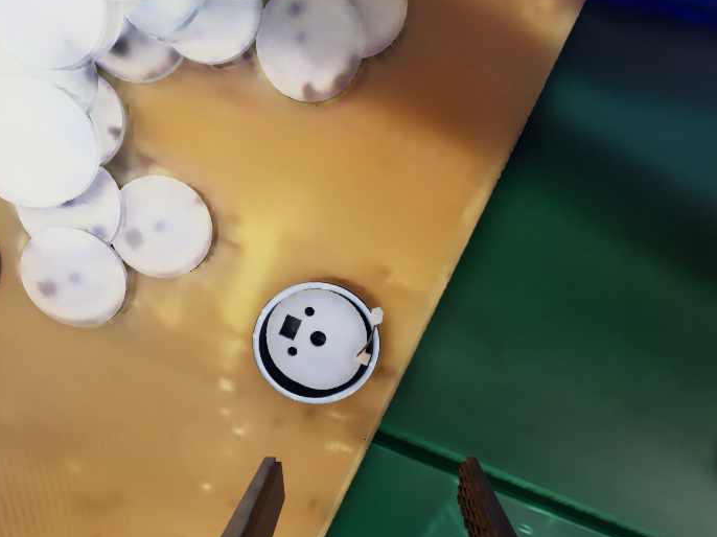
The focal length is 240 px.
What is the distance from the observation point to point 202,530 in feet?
0.493

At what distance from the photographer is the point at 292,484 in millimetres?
146

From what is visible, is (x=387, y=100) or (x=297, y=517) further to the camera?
(x=297, y=517)

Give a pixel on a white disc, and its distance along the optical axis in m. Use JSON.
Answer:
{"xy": [292, 28], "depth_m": 0.122}

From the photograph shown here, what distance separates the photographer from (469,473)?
0.088 m

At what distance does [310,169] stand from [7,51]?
5.55 inches

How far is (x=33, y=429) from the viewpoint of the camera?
0.149 metres

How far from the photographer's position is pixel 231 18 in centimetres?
12.3

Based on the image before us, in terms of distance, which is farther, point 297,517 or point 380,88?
point 297,517

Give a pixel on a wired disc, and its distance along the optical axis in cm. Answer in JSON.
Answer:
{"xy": [347, 332], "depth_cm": 12.7}

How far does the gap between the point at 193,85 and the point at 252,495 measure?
0.187m

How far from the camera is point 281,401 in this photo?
14.2cm

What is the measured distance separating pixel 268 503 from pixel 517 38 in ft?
0.790

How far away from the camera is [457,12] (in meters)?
0.121

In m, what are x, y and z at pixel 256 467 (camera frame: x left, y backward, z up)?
(0.059, -0.146, -0.121)

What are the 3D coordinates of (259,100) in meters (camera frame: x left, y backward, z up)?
(0.049, -0.129, 0.087)

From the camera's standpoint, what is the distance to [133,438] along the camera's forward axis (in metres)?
0.147

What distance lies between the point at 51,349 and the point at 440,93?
0.840 ft
